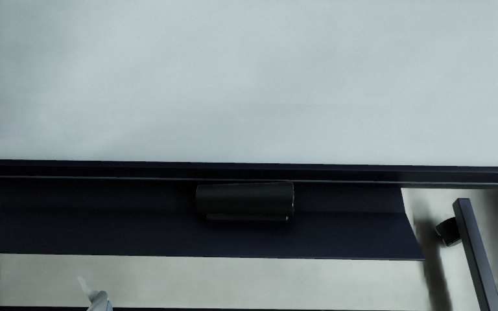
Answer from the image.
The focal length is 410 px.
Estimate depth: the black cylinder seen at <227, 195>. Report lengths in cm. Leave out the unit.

15

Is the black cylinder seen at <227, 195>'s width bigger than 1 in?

no

